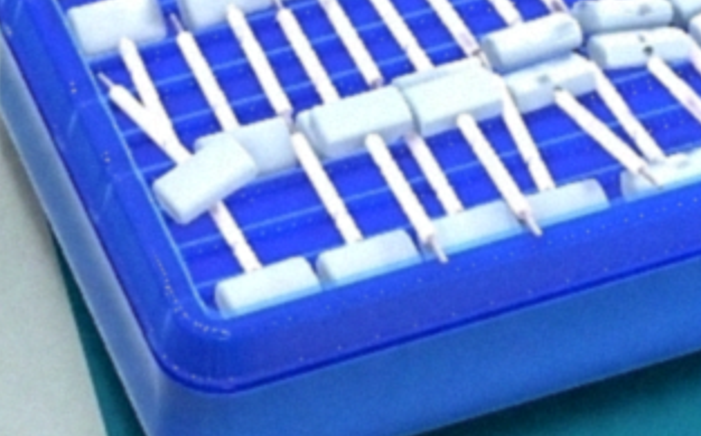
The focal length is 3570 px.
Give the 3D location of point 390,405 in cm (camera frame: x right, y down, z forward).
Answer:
(1.4, 6.6, 125.7)

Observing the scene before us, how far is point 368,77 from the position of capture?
4.312ft

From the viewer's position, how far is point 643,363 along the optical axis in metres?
1.293

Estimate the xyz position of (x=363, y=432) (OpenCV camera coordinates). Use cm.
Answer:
(0.5, 7.6, 125.8)

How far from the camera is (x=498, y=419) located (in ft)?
4.285

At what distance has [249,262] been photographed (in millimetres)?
1252

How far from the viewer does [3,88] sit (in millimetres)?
1358

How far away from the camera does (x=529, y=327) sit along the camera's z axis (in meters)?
1.262

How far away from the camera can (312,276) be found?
124.5cm

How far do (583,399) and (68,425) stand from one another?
189 millimetres

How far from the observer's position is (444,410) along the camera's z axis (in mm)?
1266

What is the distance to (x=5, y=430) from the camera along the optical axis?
1294mm

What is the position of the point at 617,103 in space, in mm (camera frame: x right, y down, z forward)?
(98, -42, 1307)
